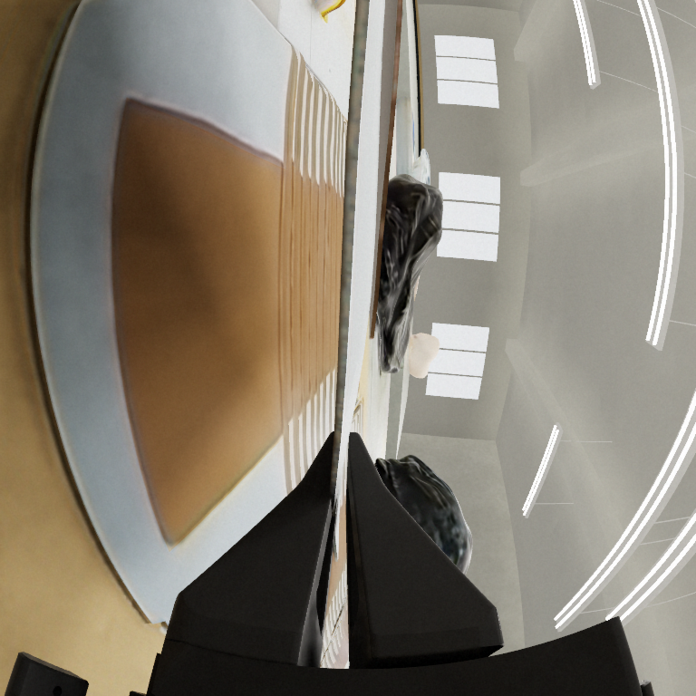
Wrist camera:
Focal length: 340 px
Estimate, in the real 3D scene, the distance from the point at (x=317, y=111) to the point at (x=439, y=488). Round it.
Approx. 89 centimetres
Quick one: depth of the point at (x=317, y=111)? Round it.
Approx. 26 centimetres
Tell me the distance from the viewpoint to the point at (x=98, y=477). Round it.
Approx. 10 centimetres
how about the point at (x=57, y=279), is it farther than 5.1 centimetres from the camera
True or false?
True
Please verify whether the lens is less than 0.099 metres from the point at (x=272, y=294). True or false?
False
